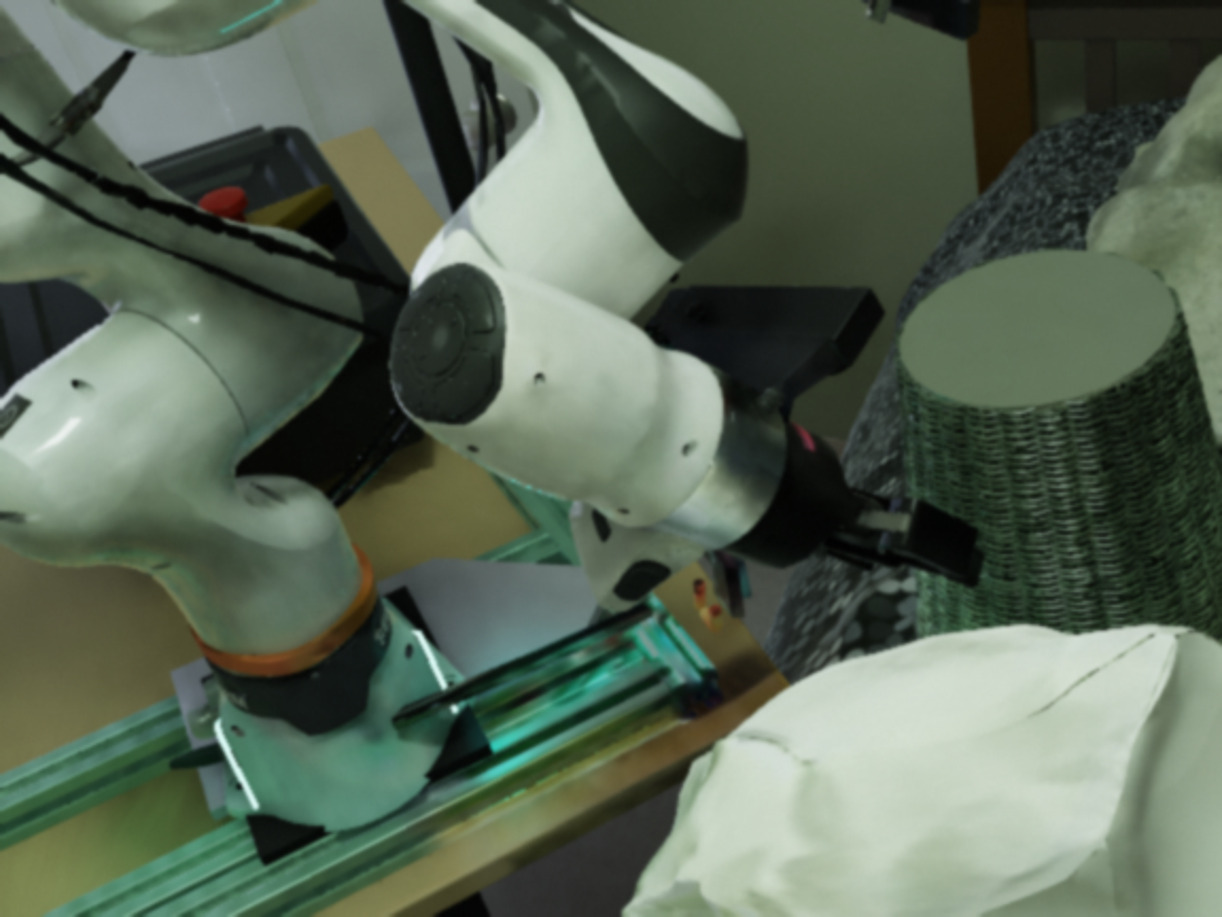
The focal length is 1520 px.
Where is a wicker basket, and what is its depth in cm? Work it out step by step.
Location: (964, 357)
Edge pixels: (906, 475), (1217, 450)
Apparent size = sqrt((1217 - 906)**2 + (475 - 450)**2) = 312 px
Physical size ~ 21.4 cm
Depth = focal length * physical size / apparent size = 1520 * 21.4 / 312 = 104.3 cm
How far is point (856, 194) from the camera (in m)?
2.214
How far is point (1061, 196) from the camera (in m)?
1.701
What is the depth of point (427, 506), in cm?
138.0
